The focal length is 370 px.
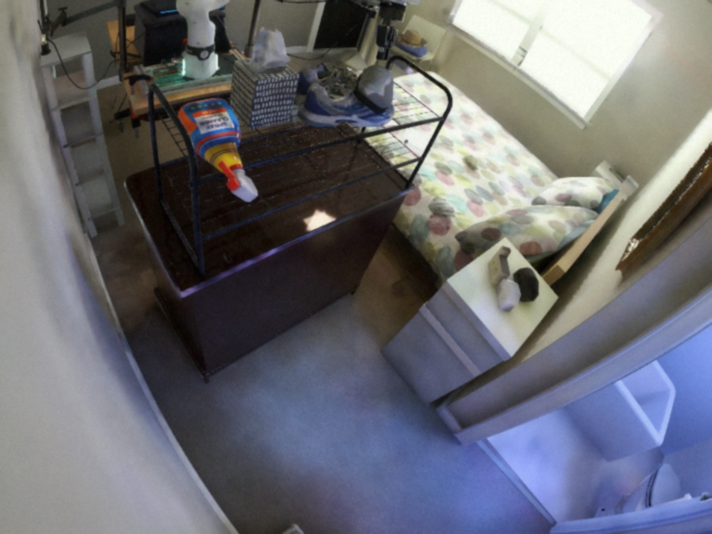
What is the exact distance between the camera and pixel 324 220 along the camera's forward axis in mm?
1104

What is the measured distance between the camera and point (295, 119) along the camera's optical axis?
2.346 metres

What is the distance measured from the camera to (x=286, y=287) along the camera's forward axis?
1.261 metres

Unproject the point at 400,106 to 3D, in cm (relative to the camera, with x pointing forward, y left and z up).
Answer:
(251.1, -32.4, 118.5)

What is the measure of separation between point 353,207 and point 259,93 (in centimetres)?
54.4

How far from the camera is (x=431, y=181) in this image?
2.009 m

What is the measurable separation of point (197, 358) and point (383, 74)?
1248 millimetres

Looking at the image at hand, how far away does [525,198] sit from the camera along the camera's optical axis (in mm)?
2288

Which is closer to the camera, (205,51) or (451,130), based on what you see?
(205,51)

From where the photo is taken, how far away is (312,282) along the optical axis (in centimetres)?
139.7

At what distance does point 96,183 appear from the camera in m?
1.680

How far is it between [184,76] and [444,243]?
147.2 cm

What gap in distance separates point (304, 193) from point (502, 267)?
747 millimetres

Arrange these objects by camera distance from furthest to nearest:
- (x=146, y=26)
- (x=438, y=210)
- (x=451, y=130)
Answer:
(x=451, y=130)
(x=438, y=210)
(x=146, y=26)

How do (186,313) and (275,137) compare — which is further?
(275,137)

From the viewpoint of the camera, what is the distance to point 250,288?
1.082m

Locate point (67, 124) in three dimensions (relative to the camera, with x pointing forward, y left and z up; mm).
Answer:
(1237, 1338, 659)

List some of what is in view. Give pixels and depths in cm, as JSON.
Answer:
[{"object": "sneaker", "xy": [337, 109], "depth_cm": 81.7}, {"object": "patterned tissue dispenser", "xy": [272, 89], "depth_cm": 71.3}, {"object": "grey slipper", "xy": [376, 79], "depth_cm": 80.3}]
